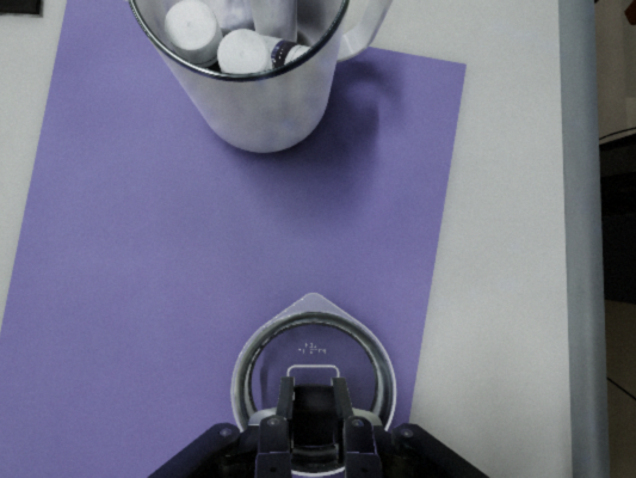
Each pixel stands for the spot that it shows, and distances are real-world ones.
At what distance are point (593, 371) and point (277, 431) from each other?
226 mm

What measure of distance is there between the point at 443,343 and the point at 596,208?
0.142m

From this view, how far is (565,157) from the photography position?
0.791 ft

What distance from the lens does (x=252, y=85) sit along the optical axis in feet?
0.428

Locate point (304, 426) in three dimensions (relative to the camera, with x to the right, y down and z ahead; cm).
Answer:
(-0.8, 10.1, 19.0)

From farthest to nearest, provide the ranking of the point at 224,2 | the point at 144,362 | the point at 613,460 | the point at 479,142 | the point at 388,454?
the point at 613,460
the point at 479,142
the point at 144,362
the point at 224,2
the point at 388,454

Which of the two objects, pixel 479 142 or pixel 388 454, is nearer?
pixel 388 454

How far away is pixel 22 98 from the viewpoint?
8.58 inches

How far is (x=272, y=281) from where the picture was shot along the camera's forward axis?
22.2 cm

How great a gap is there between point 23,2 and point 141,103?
0.097 m

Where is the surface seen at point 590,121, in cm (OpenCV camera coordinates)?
(18.6, -8.1, 24.9)

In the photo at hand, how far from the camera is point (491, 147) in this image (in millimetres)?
238

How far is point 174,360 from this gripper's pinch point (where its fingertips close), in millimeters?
92

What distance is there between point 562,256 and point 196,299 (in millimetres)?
240

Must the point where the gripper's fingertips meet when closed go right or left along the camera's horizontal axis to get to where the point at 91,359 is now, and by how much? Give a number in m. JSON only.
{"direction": "left", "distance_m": 0.139}

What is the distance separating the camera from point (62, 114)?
216 mm

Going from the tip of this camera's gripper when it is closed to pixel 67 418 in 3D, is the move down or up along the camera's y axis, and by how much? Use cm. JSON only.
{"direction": "down", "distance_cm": 2.7}

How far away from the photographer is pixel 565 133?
24.1 cm

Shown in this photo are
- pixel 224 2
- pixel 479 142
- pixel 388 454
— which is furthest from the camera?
pixel 479 142

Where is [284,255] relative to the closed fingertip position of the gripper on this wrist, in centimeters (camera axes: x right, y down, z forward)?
(-1.9, -7.3, 3.4)

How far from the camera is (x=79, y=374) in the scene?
213 millimetres

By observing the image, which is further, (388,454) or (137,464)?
(137,464)

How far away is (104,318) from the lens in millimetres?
215

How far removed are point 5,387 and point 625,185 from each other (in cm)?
84.8

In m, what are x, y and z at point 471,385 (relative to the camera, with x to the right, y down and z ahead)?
(0.099, 0.095, 0.232)

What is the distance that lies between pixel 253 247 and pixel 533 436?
21.9 cm

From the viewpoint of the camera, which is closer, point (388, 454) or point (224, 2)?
point (388, 454)
